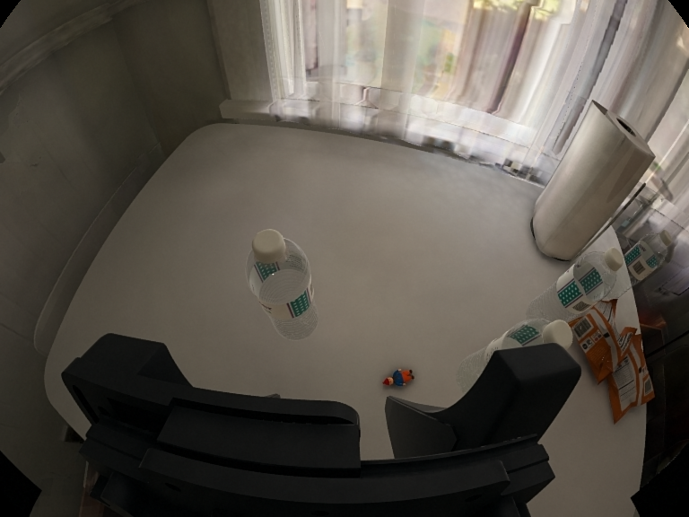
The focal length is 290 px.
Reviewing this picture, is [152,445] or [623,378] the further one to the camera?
[623,378]

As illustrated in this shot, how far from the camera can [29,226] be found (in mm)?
440

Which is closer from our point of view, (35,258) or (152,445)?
(152,445)

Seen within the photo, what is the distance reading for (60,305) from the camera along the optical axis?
1.929 feet

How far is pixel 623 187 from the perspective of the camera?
0.933 ft

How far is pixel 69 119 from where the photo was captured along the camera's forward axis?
0.483 metres

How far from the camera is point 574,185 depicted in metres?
0.350

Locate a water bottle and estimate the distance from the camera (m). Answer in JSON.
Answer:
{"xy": [286, 302], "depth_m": 0.265}

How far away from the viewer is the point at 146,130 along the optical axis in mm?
817

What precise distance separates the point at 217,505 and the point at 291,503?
0.043 ft

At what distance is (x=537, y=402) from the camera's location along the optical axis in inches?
1.75

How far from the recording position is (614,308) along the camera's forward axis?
13.61 inches

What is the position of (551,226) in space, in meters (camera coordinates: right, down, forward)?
(0.377, -0.058, 0.424)

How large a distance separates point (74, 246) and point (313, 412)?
104.8 cm

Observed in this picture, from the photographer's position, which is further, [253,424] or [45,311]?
[45,311]

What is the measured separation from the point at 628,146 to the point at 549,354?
0.434 metres

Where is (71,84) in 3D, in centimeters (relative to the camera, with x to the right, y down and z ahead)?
(-78.7, -50.0, 43.6)

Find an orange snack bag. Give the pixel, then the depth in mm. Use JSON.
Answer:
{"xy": [607, 353], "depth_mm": 317}

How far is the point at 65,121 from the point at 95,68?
192 mm

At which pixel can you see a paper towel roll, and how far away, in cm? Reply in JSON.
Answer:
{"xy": [571, 190], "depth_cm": 35.9}
